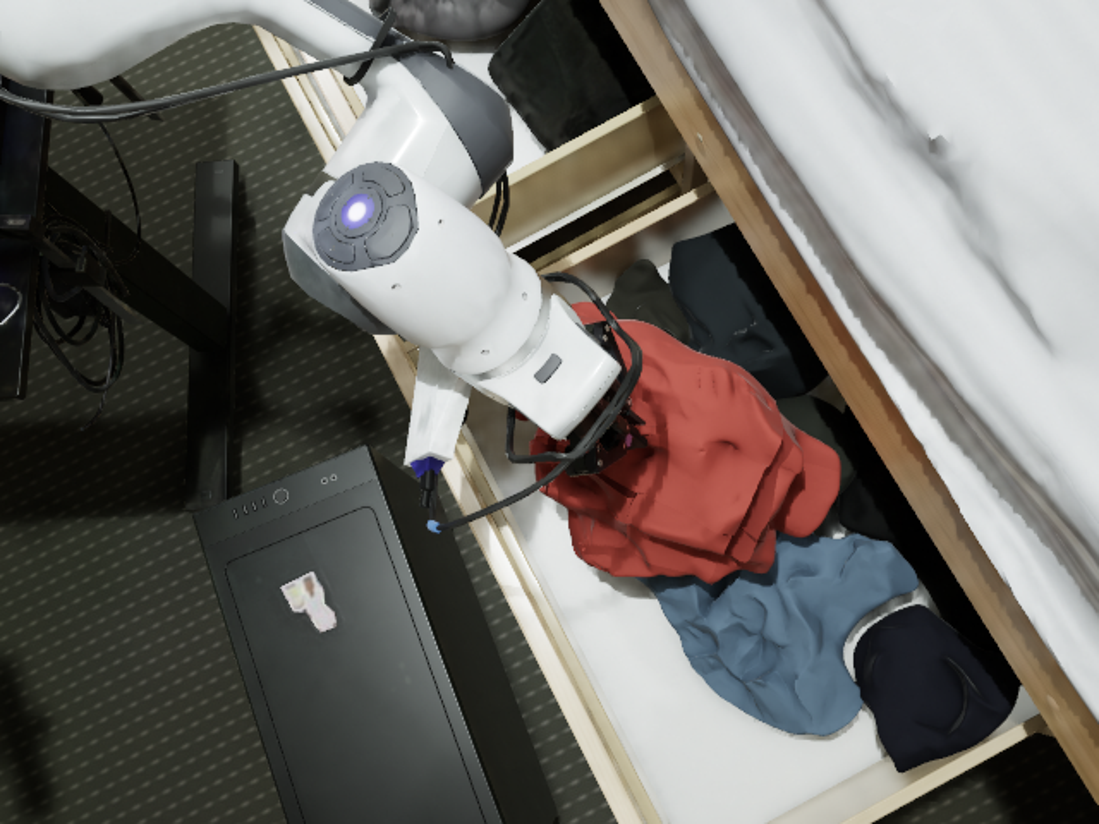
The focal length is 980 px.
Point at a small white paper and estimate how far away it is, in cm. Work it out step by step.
Location: (308, 593)
Edges: (297, 578), (325, 631)
Span in pixels = sqrt((325 - 297)**2 + (631 - 578)**2) = 60 px
Physical span ~ 7.2 cm
Distance from the camera = focal length * physical span / span in pixels = 980 * 7.2 / 60 = 117.6 cm
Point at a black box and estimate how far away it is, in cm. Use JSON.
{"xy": [419, 685], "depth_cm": 113.6}
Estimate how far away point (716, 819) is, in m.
0.987
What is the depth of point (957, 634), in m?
0.920
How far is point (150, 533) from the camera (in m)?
1.688
